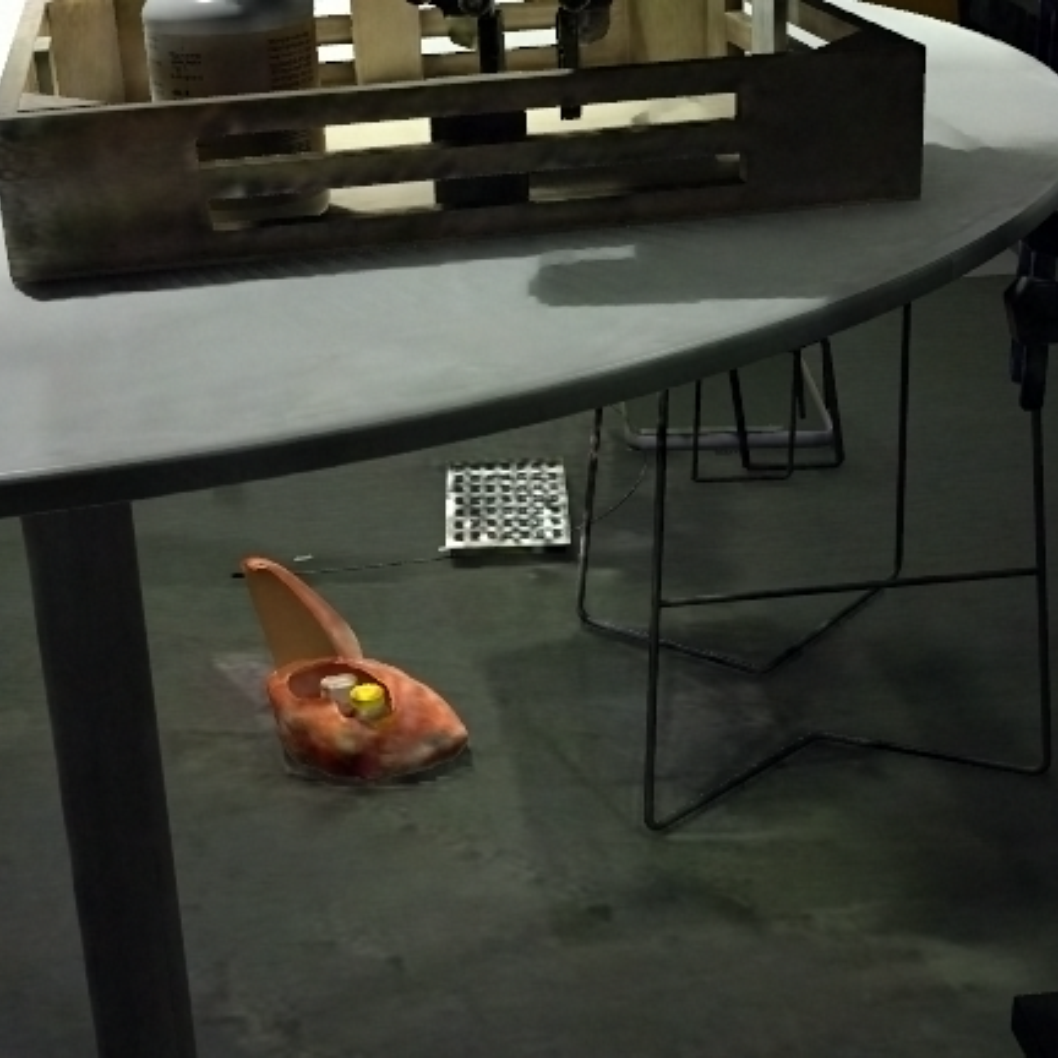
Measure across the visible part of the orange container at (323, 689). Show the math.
Actual size ≈ 15.1 cm
Endpoints: (281, 740), (359, 647)
Size in pixels = sqrt((359 - 281)^2 + (740 - 647)^2) = 121 px
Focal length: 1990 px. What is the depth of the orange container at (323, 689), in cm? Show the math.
Depth = focal length * actual size / size in pixels = 1990 * 15.1 / 121 = 248.3 cm
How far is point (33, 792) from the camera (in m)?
2.37
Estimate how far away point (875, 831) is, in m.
2.25
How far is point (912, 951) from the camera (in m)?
2.04
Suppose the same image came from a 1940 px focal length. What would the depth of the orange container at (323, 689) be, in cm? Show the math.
Depth = focal length * actual size / size in pixels = 1940 * 15.1 / 121 = 242.1 cm
